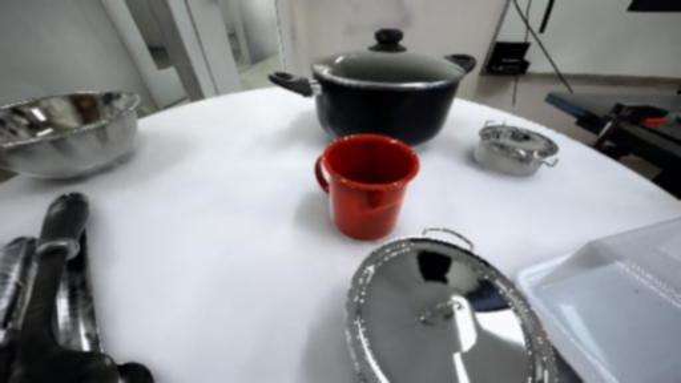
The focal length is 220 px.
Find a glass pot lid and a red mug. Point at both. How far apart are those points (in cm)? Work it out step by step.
Glass pot lid: at (399, 73), depth: about 28.6 cm
Red mug: at (361, 202), depth: about 19.3 cm
Difference in the image plane: about 17.3 cm
Depth difference = 28.6 - 19.3 = 9.3 cm
Distance = sqrt(difference in the image plane^2 + depth difference^2) = sqrt(17.3^2 + 9.3^2) = 19.6 cm
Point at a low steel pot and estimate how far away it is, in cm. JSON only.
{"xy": [523, 169], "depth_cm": 30.9}
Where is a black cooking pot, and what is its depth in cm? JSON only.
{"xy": [381, 111], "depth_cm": 29.9}
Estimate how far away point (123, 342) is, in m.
0.16
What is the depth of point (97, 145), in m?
0.29
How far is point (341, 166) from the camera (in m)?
0.25
